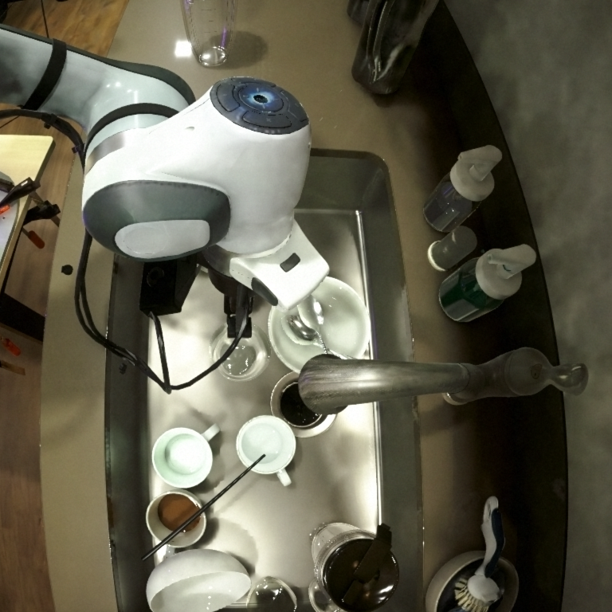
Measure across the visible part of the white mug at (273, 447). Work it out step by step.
Physical size ≈ 8.9 cm
Opposite edges: (239, 431), (293, 457)
Apparent size = √((293 − 239)² + (457 − 431)²) = 60 px
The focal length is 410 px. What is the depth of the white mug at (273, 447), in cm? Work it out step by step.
Distance from the camera = focal length × physical size / apparent size = 410 × 8.9 / 60 = 60.8 cm
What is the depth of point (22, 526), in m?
1.128
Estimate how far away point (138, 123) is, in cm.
26.4
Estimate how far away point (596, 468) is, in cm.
34.1
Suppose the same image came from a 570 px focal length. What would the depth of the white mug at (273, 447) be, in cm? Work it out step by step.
Distance from the camera = focal length × physical size / apparent size = 570 × 8.9 / 60 = 84.5 cm
